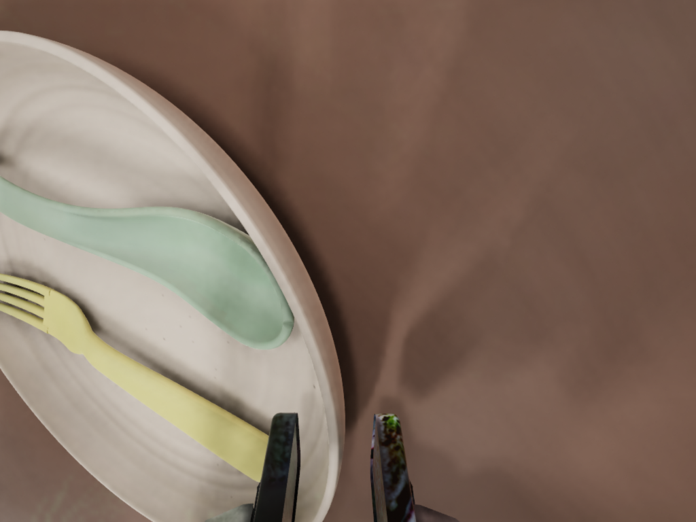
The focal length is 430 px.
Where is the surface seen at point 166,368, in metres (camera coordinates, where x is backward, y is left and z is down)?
(-0.181, 0.077, 0.046)

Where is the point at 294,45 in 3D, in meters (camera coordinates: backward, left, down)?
(-0.106, 0.013, -0.053)

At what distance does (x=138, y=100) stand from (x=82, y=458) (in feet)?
0.637

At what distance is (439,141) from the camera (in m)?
0.099

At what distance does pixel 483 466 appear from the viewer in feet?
0.430

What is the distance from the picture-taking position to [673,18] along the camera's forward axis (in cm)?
7.2

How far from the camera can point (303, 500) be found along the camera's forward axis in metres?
0.150

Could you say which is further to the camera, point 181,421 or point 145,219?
point 181,421

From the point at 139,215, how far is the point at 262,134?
0.147 feet

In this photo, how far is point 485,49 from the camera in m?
0.087

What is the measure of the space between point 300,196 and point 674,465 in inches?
4.60

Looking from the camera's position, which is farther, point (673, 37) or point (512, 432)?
point (512, 432)

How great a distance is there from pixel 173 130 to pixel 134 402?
0.164 m

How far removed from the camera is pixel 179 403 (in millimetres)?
168

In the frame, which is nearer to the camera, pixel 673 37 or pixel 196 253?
pixel 673 37

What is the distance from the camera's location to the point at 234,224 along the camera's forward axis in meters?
0.129

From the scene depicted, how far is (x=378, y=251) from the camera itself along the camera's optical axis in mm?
118

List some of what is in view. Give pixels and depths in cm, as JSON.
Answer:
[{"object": "light green spoon", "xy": [190, 271], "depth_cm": 14.0}, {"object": "yellow fork", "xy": [149, 388], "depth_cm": 17.2}]
